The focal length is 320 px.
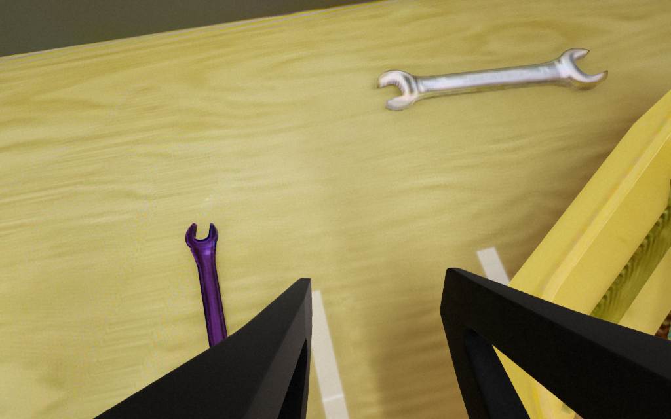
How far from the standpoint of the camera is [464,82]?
0.697 ft

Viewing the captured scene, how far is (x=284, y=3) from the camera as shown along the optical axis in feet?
0.844

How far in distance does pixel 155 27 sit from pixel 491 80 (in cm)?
25.9

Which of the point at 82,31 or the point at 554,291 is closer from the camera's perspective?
the point at 554,291

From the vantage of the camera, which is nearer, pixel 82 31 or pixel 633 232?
pixel 633 232

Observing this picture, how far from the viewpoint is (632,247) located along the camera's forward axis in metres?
0.174

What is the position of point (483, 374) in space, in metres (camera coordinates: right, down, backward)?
(0.030, 0.033, -0.063)

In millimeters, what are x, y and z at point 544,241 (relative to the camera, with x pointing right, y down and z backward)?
(107, 17, -162)

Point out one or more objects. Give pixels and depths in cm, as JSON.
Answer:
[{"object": "silver wrench", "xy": [410, 90], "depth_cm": 20.9}, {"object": "purple wrench", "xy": [208, 281], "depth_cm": 16.8}]

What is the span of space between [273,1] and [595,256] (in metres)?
0.284

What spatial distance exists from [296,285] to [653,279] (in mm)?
203

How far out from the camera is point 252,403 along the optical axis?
0.099 ft

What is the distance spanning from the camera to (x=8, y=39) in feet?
0.792

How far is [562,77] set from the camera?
0.699 feet

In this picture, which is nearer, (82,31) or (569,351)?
(569,351)

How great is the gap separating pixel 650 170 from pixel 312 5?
0.871 ft

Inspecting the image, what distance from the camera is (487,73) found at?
0.705ft

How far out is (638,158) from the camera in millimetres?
118
